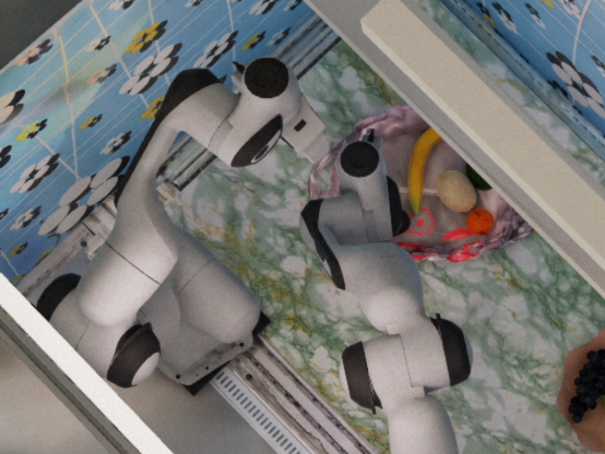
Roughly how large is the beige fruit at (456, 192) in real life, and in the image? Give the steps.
Physical size ~ 8.5 cm
Opposite edges: (446, 171), (466, 211)
Size in the image = sqrt((466 - 446)**2 + (211 - 171)**2) = 45 px
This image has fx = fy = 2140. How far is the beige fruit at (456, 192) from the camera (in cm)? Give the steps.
Distance = focal length * physical size / size in the image = 2140 * 8.5 / 45 = 404.2 cm
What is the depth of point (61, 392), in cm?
308.4
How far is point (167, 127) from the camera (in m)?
3.35
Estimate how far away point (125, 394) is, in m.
4.05
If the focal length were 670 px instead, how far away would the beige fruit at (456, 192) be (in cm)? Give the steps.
Distance = focal length * physical size / size in the image = 670 * 8.5 / 45 = 126.6 cm
